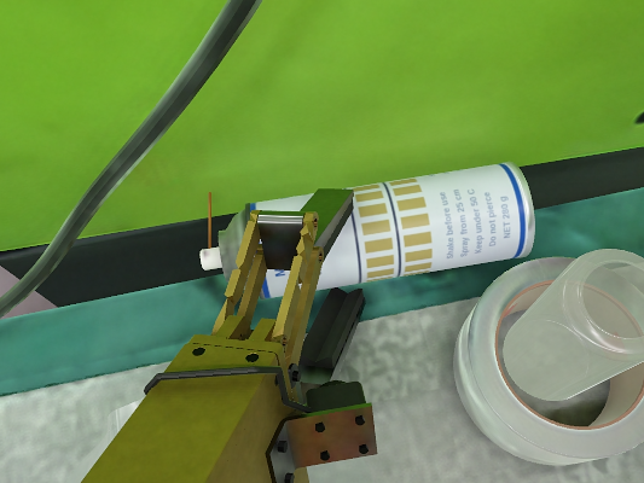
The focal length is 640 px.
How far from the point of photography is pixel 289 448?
0.254 m

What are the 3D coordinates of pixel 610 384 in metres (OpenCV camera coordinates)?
(0.167, 0.083, 0.369)

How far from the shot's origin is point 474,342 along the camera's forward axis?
33.3cm

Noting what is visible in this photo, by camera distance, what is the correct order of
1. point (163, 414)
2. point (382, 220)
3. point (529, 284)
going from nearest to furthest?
point (163, 414)
point (529, 284)
point (382, 220)

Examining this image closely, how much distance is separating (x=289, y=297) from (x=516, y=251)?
0.179 meters

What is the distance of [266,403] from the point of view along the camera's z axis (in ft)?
0.770

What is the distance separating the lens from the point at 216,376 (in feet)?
0.752

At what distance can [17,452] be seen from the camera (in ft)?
1.196

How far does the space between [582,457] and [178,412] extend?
203mm

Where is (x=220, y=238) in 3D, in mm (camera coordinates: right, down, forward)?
(-61, -2, 384)

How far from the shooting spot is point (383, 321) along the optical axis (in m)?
0.389

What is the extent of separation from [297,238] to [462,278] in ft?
0.542

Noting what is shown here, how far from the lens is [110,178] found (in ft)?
0.805

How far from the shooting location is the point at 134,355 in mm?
403

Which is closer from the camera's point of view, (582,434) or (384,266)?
(582,434)

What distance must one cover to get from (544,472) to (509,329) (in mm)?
82

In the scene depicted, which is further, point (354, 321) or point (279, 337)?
point (354, 321)
